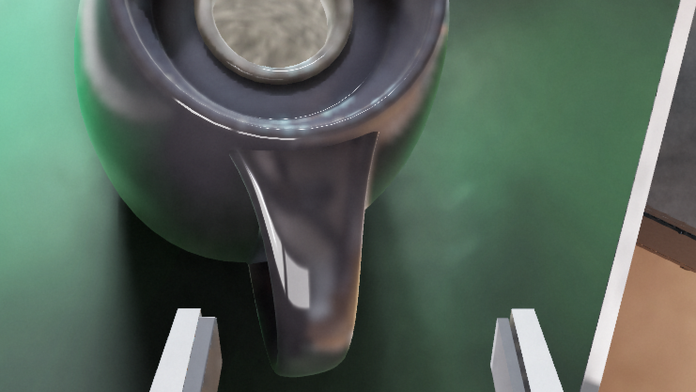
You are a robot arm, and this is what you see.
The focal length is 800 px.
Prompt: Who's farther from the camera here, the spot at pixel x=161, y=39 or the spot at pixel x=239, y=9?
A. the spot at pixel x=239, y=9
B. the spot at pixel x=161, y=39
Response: A

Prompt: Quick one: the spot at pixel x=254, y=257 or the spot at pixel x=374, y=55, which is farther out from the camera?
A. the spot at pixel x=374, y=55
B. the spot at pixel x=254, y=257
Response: B

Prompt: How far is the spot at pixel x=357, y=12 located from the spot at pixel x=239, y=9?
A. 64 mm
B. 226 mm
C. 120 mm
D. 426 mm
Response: C

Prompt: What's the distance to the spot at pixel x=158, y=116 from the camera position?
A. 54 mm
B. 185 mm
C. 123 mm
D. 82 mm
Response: B

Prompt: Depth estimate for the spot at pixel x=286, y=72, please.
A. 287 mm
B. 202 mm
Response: B

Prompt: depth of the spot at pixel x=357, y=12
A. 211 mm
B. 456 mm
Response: A

